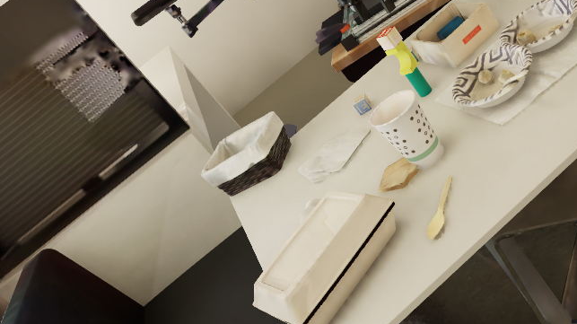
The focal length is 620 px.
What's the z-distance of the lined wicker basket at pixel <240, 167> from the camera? Close to 137.4 cm.
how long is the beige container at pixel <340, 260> Maybe 21.4 cm.
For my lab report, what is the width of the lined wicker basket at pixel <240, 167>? My estimate is 21.2 cm.
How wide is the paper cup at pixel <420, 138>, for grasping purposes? Just about 7.2 cm.
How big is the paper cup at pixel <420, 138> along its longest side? That's around 13.3 cm.
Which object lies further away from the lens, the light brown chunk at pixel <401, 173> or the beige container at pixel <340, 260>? The more distant is the light brown chunk.
